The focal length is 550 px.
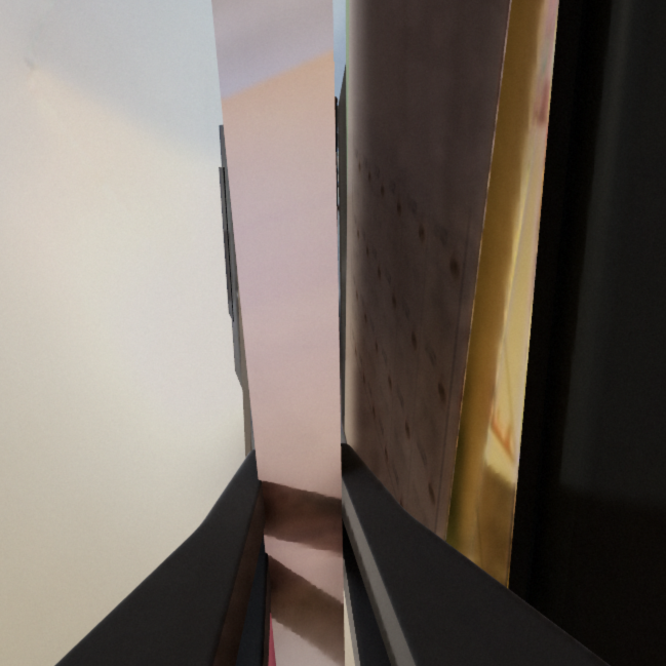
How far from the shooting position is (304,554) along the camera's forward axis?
4.03 inches

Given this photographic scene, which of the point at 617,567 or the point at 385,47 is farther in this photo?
the point at 385,47

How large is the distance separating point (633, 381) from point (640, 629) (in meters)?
0.065

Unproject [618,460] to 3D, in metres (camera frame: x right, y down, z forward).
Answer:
(0.062, 0.028, 0.121)

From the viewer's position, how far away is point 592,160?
4.20 inches

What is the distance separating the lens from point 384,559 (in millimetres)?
68

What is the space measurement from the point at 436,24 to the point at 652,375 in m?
0.092

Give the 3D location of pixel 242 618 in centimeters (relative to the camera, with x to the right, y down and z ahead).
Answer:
(-1.2, 3.7, 7.0)

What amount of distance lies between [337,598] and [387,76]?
0.160 meters

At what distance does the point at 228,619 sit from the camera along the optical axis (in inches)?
2.36

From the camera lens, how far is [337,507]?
0.099m

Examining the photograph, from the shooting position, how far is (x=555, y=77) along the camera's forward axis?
0.107 meters

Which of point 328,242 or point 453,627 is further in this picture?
point 328,242

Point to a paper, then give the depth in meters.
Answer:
(300, 275), 0.079 meters

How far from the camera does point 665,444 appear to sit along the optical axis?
12.1 cm

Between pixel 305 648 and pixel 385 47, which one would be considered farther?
pixel 385 47

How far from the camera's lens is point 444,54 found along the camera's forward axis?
0.401 feet

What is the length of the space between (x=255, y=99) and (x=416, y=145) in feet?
0.299
